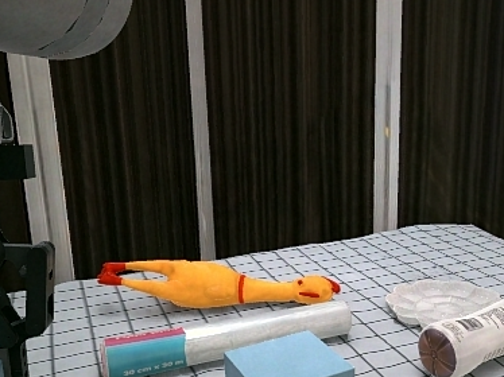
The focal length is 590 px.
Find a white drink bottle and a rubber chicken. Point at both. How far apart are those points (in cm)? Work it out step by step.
White drink bottle: pixel (444, 341), depth ≈ 64.4 cm
Rubber chicken: pixel (198, 275), depth ≈ 83.6 cm
Difference in the image plane ≈ 31.7 cm
Depth difference = 83.6 - 64.4 = 19.2 cm
Straight-line distance = √(difference in the image plane² + depth difference²) = √(31.7² + 19.2²) = 37.1 cm
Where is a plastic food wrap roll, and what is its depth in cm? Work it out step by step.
Pixel: (162, 344)
Opposite edges: (101, 362), (351, 320)
Span in pixels = √((351 - 101)² + (362 - 320)²) = 254 px
Real span ≈ 29.6 cm
Depth = focal length × real span / span in pixels = 590 × 29.6 / 254 = 68.8 cm
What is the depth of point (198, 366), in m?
0.693
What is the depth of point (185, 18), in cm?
133.5
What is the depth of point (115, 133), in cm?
116.2
